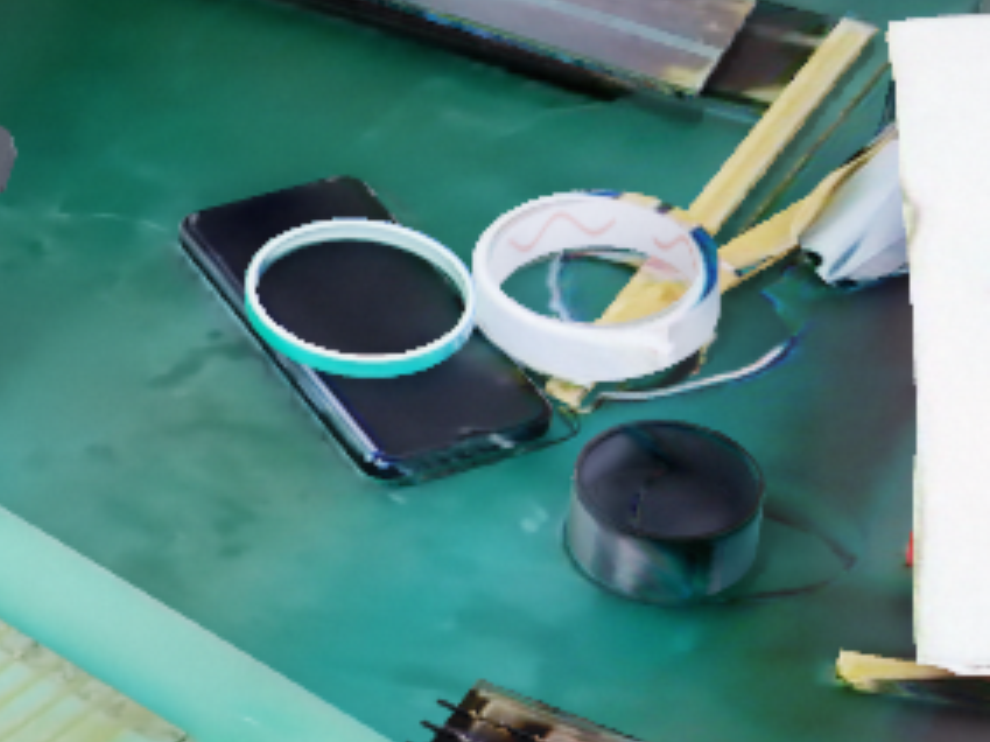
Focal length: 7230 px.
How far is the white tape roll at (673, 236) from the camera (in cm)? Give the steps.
Physical size ≈ 8.7 cm
Edges: (476, 285), (720, 285)
Size in pixels = 720 - 476 = 244 px
Depth = focal length · physical size / size in pixels = 7230 · 8.7 / 244 = 257.8 cm
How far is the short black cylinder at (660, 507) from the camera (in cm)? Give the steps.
Physical size ≈ 6.5 cm
Edges: (570, 495), (758, 522)
Size in pixels = √((758 - 570)² + (522 - 495)²) = 190 px
Depth = focal length · physical size / size in pixels = 7230 · 6.5 / 190 = 247.3 cm
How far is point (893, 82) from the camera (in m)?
2.69
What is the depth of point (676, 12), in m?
2.72
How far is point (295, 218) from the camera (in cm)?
261.7
